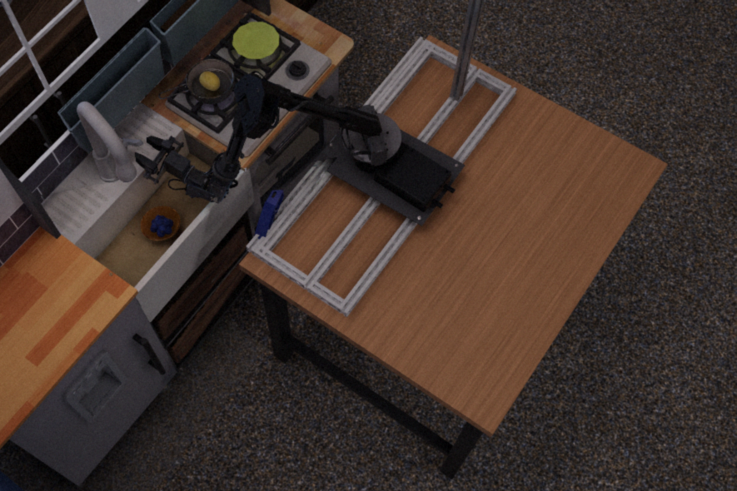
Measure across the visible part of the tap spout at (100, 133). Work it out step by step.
Physical size ≈ 15.8 cm
Edges: (81, 102), (129, 181)
Size in pixels = √((129 - 81)² + (181 - 102)²) = 92 px
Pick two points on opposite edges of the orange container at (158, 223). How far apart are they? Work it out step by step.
Physical size ≈ 8.1 cm
Edges: (140, 223), (180, 223)
Size in pixels = 180 - 140 = 40 px
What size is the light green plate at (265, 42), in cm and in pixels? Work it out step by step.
Physical size ≈ 9.4 cm
Edges: (233, 40), (278, 40)
Size in pixels = 278 - 233 = 45 px
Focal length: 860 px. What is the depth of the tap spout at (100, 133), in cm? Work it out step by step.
Distance = focal length · physical size / size in pixels = 860 · 15.8 / 92 = 147.7 cm
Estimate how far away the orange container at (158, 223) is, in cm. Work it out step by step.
Distance = focal length · physical size / size in pixels = 860 · 8.1 / 40 = 174.2 cm
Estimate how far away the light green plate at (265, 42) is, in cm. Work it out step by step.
Distance = focal length · physical size / size in pixels = 860 · 9.4 / 45 = 179.6 cm
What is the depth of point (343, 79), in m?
2.439
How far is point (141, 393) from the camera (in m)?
1.943
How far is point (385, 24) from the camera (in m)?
2.516
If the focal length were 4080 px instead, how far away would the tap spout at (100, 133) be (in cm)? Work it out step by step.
Distance = focal length · physical size / size in pixels = 4080 · 15.8 / 92 = 700.7 cm
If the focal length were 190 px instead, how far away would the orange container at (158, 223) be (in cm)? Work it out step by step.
Distance = focal length · physical size / size in pixels = 190 · 8.1 / 40 = 38.5 cm
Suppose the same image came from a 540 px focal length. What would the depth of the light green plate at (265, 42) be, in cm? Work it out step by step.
Distance = focal length · physical size / size in pixels = 540 · 9.4 / 45 = 112.8 cm
